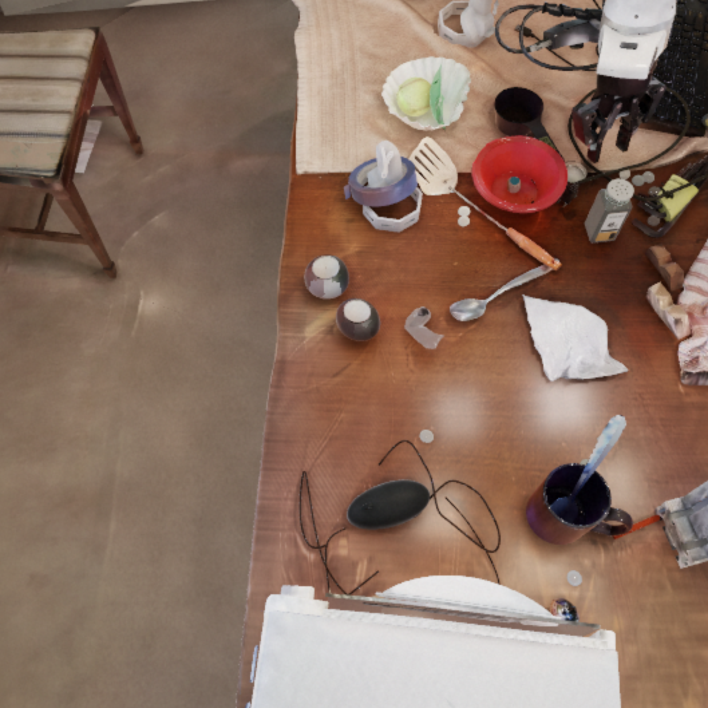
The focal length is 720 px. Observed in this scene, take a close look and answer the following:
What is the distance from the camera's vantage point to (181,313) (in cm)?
199.9

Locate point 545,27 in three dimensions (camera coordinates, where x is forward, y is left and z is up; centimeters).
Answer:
(137.0, -35.6, 60.7)

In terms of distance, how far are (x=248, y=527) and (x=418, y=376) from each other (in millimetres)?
848

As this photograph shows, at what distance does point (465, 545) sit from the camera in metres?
0.95

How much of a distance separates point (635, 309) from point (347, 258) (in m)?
0.45

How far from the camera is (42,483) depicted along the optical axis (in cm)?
178.1

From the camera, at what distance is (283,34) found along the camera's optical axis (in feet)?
8.19

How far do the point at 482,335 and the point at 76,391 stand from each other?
1.24m

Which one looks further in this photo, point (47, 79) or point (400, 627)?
point (47, 79)

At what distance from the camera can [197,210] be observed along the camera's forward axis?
215.9 cm

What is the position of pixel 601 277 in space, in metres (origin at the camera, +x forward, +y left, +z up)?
(1.132, -0.383, 0.118)

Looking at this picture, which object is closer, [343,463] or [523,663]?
[523,663]

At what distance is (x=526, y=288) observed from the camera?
112.4cm

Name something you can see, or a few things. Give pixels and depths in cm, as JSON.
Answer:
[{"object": "grey bottle", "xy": [609, 224], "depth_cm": 111.9}, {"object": "red bowl", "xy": [548, 180], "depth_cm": 118.7}, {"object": "black mouse", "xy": [398, 506], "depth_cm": 93.3}, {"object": "orange handled utensil", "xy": [439, 185], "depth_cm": 120.5}, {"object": "aluminium stand", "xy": [704, 530], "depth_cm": 89.5}]

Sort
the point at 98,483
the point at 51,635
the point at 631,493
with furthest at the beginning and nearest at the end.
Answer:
the point at 98,483 → the point at 51,635 → the point at 631,493

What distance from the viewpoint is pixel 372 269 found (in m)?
1.14

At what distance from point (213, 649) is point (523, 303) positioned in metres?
1.06

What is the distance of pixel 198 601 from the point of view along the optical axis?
5.411 feet
